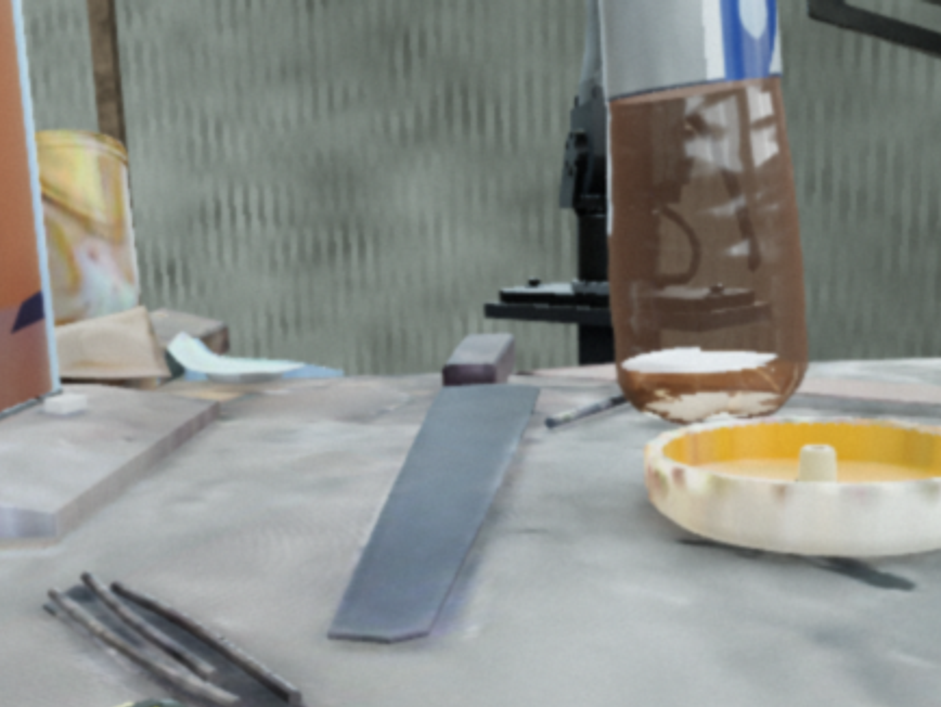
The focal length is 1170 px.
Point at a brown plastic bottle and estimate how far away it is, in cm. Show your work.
Pixel: (701, 168)
Edges: (609, 214), (797, 204)
Span in pixels = √((797 - 609)² + (214 - 204)²) = 188 px
Physical span ≈ 7.4 cm
Distance = focal length × physical span / span in pixels = 1170 × 7.4 / 188 = 46.1 cm
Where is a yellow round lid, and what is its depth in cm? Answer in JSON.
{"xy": [842, 469], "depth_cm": 38.7}
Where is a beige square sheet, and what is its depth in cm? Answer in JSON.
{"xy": [79, 348], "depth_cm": 66.3}
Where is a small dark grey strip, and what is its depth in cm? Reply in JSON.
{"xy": [150, 647], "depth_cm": 28.0}
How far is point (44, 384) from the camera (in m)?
0.55
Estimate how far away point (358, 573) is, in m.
0.32
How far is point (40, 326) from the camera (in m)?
0.55
